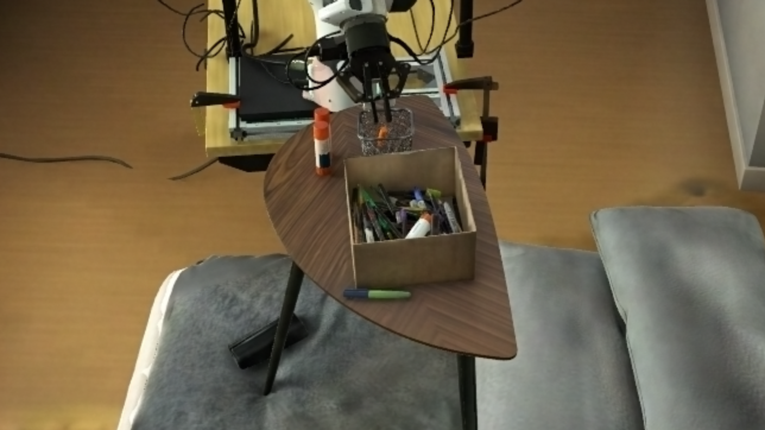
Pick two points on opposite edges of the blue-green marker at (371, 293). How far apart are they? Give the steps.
Real span ≈ 10.8 cm
Endpoints: (343, 293), (409, 293)
Apparent span = 409 - 343 = 66 px
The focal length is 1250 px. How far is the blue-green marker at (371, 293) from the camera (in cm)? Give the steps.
Distance from the camera = focal length × real span / apparent span = 1250 × 10.8 / 66 = 204.5 cm
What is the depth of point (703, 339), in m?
2.299
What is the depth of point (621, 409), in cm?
229.1
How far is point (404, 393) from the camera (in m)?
2.526
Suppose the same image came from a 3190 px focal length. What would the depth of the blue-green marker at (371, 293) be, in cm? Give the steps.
Distance from the camera = focal length × real span / apparent span = 3190 × 10.8 / 66 = 522.0 cm
